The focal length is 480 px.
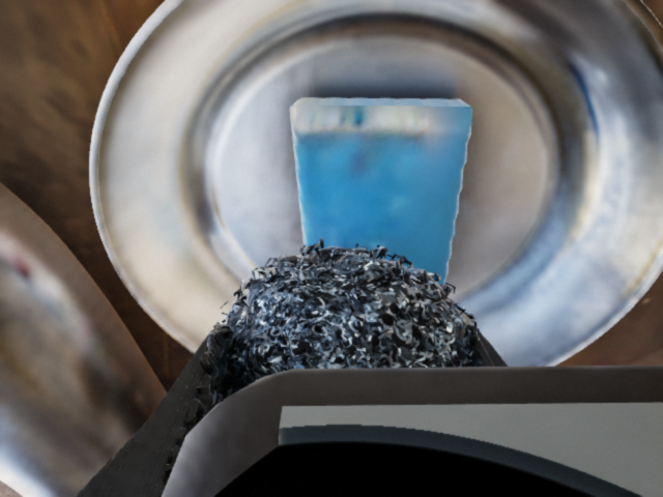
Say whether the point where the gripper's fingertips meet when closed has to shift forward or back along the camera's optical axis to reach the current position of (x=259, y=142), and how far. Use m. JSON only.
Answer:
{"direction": "forward", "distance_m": 0.033}

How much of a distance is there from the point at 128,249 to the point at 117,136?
0.139 ft

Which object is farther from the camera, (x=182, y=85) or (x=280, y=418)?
(x=182, y=85)

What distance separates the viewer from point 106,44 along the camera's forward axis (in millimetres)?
146

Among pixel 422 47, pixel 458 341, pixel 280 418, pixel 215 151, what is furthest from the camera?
pixel 215 151

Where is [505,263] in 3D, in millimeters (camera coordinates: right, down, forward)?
(68, 6, 190)

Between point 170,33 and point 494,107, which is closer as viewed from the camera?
point 170,33

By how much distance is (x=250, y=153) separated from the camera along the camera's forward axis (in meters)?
0.164

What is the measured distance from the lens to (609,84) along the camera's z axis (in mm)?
131

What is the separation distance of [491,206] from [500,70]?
49 mm

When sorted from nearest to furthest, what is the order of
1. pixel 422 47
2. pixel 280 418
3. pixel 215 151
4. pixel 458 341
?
pixel 280 418
pixel 458 341
pixel 422 47
pixel 215 151

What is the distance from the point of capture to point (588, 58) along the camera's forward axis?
5.06 inches

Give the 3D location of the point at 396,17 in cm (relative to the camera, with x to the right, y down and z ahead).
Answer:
(1.8, -6.4, 13.5)

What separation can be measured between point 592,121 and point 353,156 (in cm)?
7.4

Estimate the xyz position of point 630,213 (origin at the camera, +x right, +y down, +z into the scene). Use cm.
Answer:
(9.5, -1.1, 15.3)

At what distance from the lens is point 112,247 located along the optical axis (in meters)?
0.157

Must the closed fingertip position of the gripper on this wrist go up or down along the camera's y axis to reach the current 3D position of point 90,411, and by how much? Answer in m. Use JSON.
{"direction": "down", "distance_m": 0.035}

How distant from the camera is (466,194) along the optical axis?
0.170 metres

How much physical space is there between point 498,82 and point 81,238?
16.5cm

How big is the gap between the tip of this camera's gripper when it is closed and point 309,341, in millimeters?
24

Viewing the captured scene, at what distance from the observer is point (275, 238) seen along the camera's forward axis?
0.187 meters

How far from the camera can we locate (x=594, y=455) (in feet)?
0.051

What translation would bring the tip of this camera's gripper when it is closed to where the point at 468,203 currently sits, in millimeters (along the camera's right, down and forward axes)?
(46, -40, 45)

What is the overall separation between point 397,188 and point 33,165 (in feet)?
0.433

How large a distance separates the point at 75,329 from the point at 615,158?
18.4 cm

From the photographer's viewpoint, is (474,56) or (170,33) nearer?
(170,33)

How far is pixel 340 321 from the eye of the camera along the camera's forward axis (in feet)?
0.342
